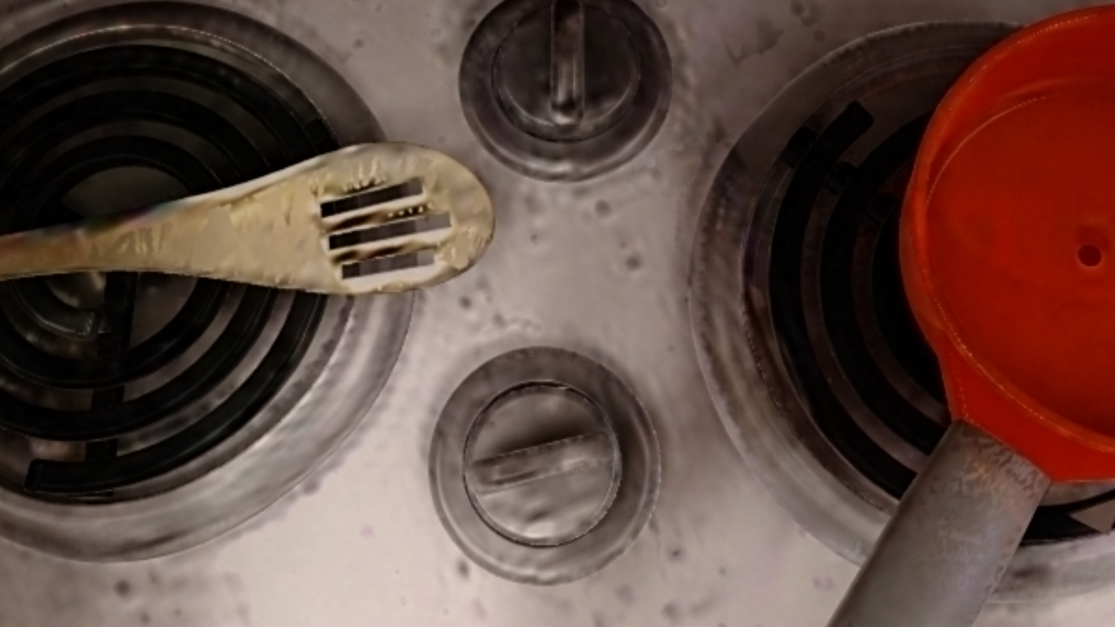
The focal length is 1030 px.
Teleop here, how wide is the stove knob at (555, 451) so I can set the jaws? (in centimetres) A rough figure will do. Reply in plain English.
3 centimeters wide.
